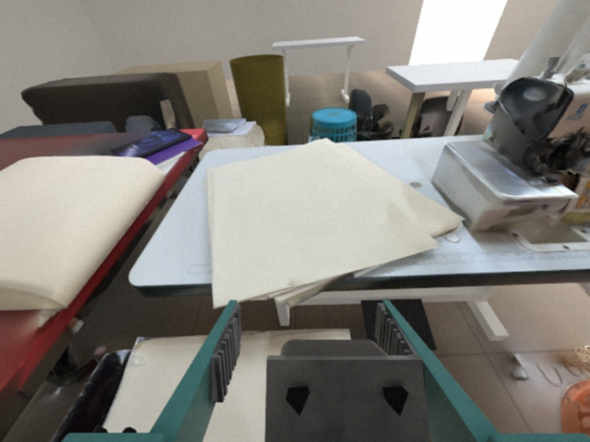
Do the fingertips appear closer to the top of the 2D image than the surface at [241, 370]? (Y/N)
Y.
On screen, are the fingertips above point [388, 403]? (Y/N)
Y.
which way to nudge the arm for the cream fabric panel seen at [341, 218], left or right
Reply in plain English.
In the photo, the cream fabric panel seen at [341, 218] is found to the right of the gripper.
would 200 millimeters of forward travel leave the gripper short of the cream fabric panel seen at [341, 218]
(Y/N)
Y
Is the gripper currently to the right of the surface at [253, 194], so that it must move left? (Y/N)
Y
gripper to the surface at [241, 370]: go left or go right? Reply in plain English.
To grasp the surface at [241, 370], the jaws have to slide left.
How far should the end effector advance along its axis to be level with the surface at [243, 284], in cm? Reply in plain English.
The remaining forward travel before the fingers are even with the surface at [243, 284] is 21.1 centimeters.
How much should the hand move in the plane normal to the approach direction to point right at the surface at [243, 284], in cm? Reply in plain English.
The sideways and vertical offset from the gripper's axis to the surface at [243, 284] is 8.9 centimeters left and 8.8 centimeters down.
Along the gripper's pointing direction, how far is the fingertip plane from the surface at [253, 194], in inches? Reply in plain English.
Ignoring sideways offset, the surface at [253, 194] is ahead of the fingertips along the gripper's pointing direction by 16.5 inches.
